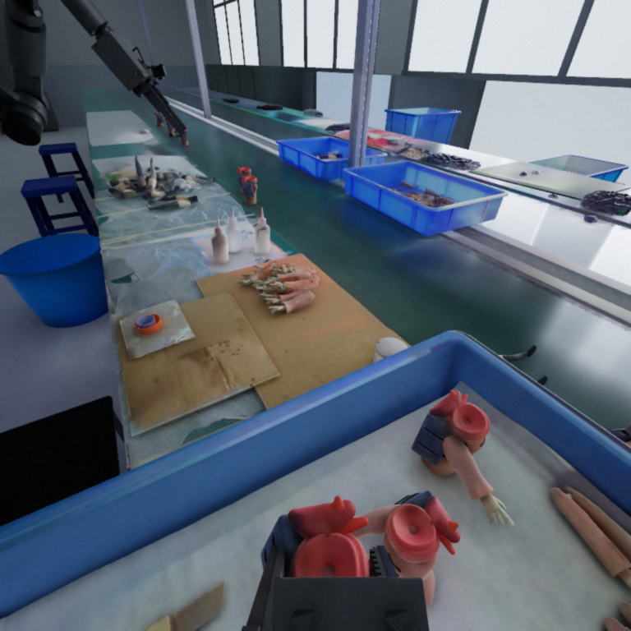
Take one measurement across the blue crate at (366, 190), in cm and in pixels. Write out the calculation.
Real span ≈ 45.5 cm
Opposite edges: (345, 174), (489, 220)
Apparent span = √((489 - 345)² + (220 - 174)²) = 151 px
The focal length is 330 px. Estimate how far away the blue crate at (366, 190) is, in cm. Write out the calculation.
Distance from the camera = focal length × real span / apparent span = 330 × 45.5 / 151 = 99.4 cm
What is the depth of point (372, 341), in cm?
51.2
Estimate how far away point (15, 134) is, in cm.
69.5
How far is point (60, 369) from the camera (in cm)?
146.4
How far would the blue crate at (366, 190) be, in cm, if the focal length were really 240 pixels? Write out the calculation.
Distance from the camera = focal length × real span / apparent span = 240 × 45.5 / 151 = 72.3 cm
